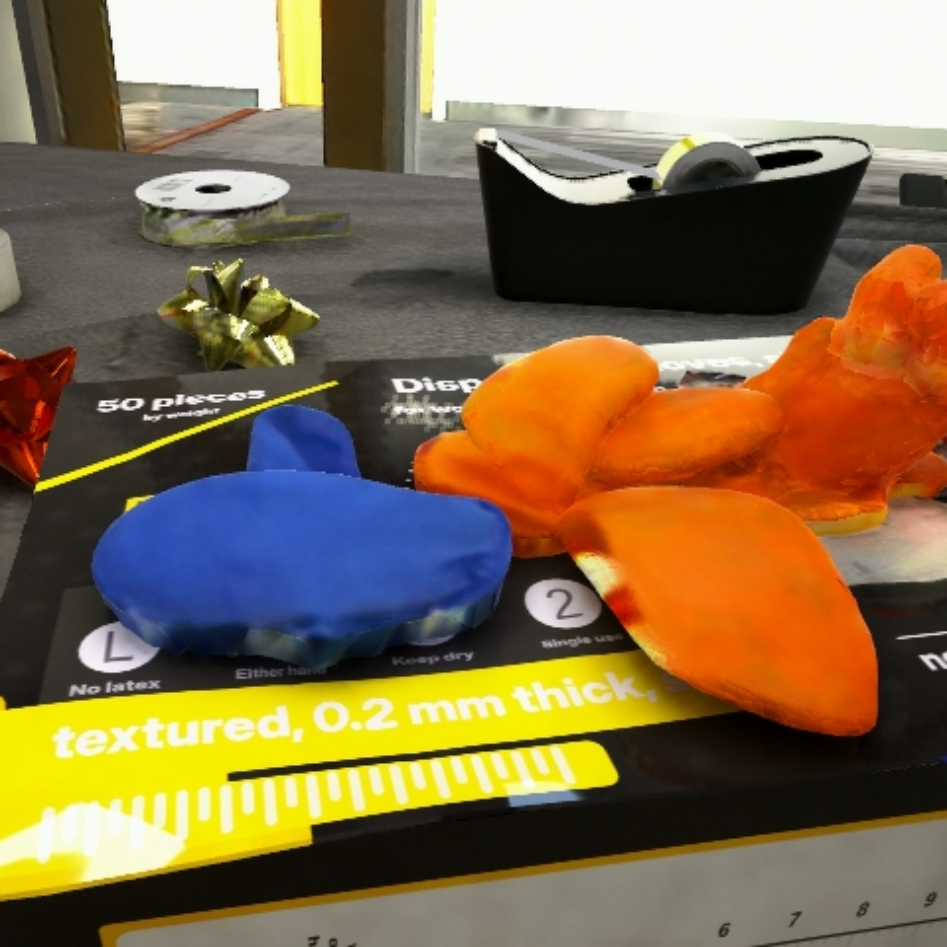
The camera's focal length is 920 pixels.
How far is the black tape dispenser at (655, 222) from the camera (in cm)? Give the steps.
Actual span ≈ 14.2 cm
Edges: (485, 219), (840, 227)
Apparent span = √((840 − 485)² + (227 − 219)²) = 355 px
Depth = focal length × actual span / apparent span = 920 × 14.2 / 355 = 36.8 cm
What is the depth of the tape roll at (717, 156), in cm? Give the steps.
Actual span ≈ 3.6 cm
Edges: (657, 163), (747, 151)
Apparent span = √((747 − 657)² + (163 − 151)²) = 91 px
Depth = focal length × actual span / apparent span = 920 × 3.6 / 91 = 36.4 cm
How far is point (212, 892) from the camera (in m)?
0.103
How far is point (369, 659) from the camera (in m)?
0.127
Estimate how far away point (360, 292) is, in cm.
41.9
